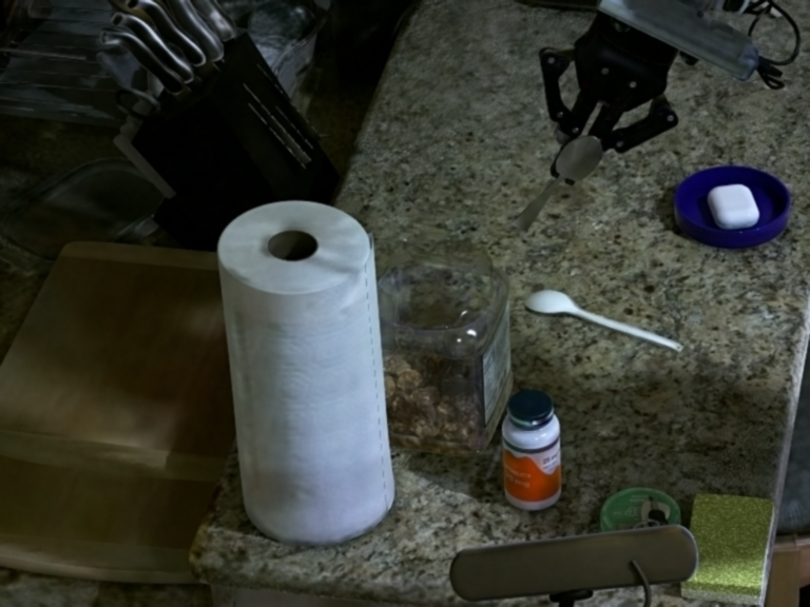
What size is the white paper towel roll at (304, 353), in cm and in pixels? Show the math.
Actual size ~ 31.0 cm
Opposite edges: (291, 201), (321, 545)
Size in pixels = sqrt((321 - 291)**2 + (545 - 201)**2) = 345 px
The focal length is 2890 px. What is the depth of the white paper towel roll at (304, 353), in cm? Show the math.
Distance = focal length * actual size / size in pixels = 2890 * 31.0 / 345 = 259.7 cm
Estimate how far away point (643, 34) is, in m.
2.37
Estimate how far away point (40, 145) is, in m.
3.27
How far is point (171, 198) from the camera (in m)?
3.08
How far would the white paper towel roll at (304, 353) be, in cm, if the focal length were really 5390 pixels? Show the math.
Distance = focal length * actual size / size in pixels = 5390 * 31.0 / 345 = 484.3 cm
